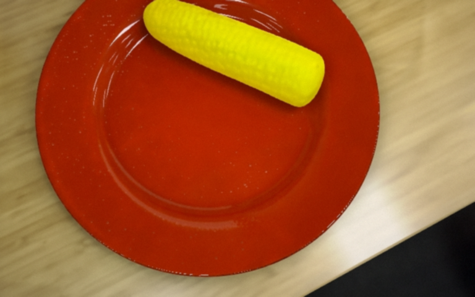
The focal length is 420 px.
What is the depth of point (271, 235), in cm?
29.4
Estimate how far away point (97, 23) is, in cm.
33.4
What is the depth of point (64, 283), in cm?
30.2
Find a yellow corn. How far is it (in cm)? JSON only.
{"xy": [300, 83], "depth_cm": 30.0}
